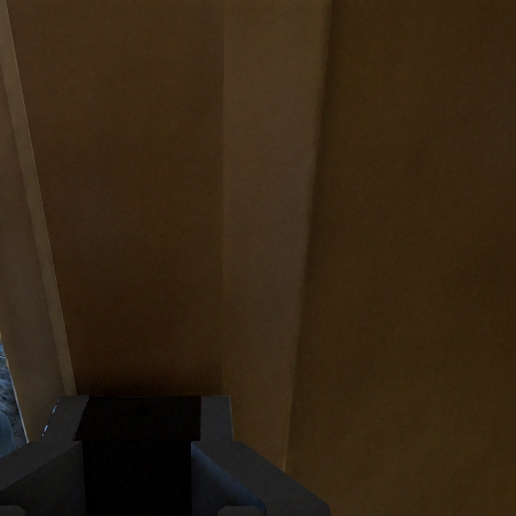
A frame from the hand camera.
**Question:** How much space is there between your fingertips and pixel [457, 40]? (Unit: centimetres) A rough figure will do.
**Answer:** 9 cm

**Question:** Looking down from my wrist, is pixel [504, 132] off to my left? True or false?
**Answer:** false

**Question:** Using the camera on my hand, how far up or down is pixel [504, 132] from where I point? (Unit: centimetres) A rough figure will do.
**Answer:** up by 5 cm

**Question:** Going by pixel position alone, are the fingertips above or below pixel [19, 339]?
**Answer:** below

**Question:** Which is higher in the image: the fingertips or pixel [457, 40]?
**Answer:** pixel [457, 40]

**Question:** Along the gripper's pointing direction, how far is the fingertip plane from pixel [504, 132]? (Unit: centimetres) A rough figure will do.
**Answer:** 2 cm

